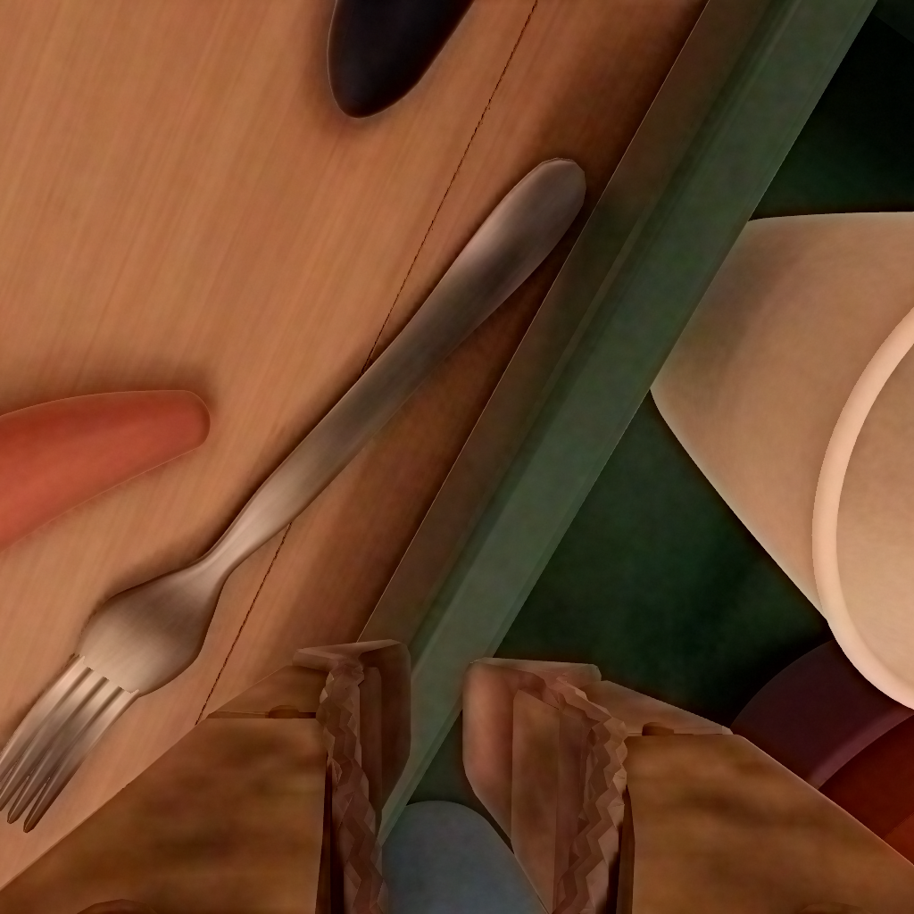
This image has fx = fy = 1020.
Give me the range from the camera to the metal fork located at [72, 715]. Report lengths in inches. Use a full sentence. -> The range from the camera to the metal fork located at [72, 715] is 10.0 in.
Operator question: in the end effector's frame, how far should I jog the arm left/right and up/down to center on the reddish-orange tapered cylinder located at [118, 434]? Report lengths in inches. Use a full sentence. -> The alignment correction needed for the reddish-orange tapered cylinder located at [118, 434] in the gripper's frame is 2.8 in to the left and 1.0 in up.
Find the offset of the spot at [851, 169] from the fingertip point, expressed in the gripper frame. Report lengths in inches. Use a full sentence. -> I can touch the spot at [851, 169] with my fingertips by moving 3.8 in to the right, 3.2 in up and 4.9 in forward.
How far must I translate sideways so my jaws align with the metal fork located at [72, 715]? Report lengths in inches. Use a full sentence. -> The left/right displacement of the metal fork located at [72, 715] relative to the tool tip is 3.7 in to the left.
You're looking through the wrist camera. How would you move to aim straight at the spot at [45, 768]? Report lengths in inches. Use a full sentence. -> Aligning the claw with the spot at [45, 768] in the gripper frame takes 4.0 in to the left and 2.5 in down.
